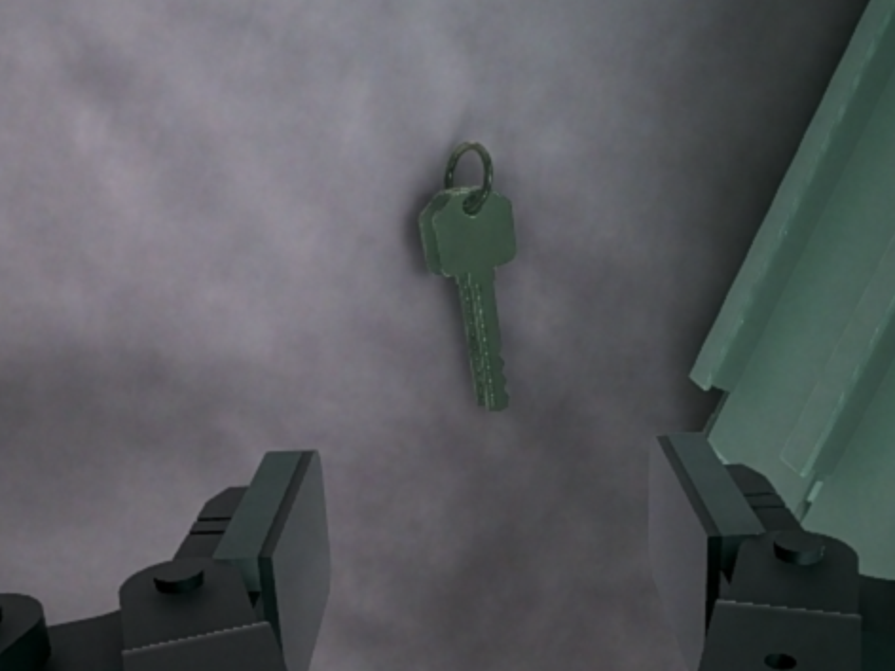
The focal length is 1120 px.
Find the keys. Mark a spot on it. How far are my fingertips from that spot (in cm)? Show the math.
Where the fingertips would meet: pixel (488, 517), depth ≈ 15.6 cm
Keys: pixel (463, 228), depth ≈ 27.0 cm
Forward = object depth - fingertip depth = 27.0 - 15.6 = 11.4 cm
Right of the fingertips ≈ -0.8 cm
Down from the fingertips ≈ -6.2 cm
Distance = √(forward² + right² + down²) = √(11.4² + (-0.8)² + (-6.2)²) = 13.0 cm
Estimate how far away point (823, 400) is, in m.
0.246
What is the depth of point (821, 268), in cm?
28.8
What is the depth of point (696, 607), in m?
0.130
